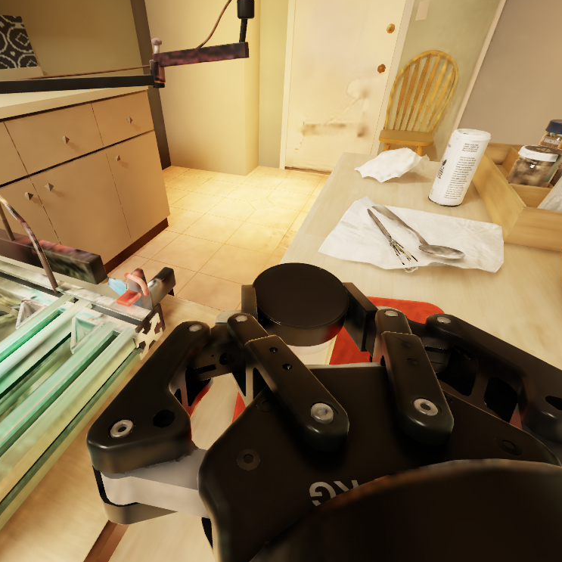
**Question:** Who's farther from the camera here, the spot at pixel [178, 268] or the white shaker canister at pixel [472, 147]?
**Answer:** spot at pixel [178, 268]

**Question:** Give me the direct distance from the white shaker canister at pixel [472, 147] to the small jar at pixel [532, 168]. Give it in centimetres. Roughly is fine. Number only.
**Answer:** 9

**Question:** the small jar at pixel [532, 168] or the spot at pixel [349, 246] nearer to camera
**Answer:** spot at pixel [349, 246]

